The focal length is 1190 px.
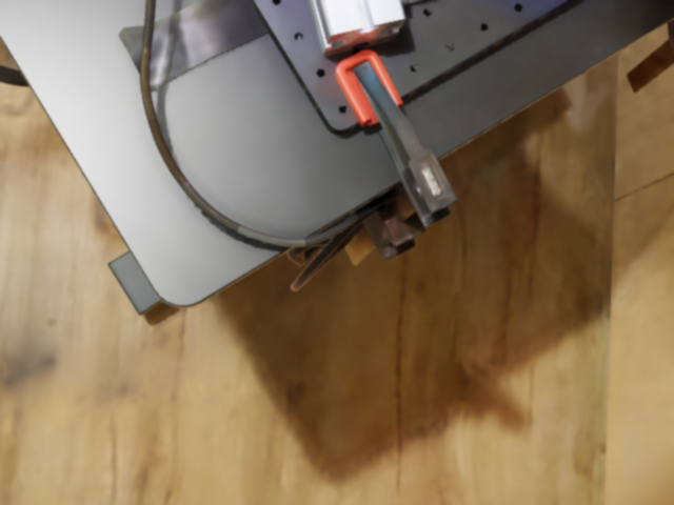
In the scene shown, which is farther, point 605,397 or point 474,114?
point 605,397

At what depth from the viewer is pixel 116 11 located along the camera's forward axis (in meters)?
0.71

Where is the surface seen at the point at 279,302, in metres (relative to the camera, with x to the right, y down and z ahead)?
(-0.069, 0.060, 1.441)

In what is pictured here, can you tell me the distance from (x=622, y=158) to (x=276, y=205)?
0.77 meters

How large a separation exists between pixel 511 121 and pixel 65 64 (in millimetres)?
883

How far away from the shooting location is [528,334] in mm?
1470

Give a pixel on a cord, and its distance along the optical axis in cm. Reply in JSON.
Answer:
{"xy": [296, 242], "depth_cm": 69.7}

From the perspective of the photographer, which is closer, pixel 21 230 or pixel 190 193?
pixel 190 193

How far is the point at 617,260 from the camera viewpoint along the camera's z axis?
1.37 metres

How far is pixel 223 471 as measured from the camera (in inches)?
55.49

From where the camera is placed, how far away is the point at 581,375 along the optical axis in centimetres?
147.2

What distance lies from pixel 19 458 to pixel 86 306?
191 mm

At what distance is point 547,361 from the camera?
57.83 inches

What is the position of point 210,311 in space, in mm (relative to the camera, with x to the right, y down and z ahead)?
(-152, 71, 1430)

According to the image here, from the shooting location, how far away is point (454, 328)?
1.46m

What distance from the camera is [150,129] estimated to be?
705 millimetres

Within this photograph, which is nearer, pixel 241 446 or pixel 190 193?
pixel 190 193

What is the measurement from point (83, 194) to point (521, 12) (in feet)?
2.69
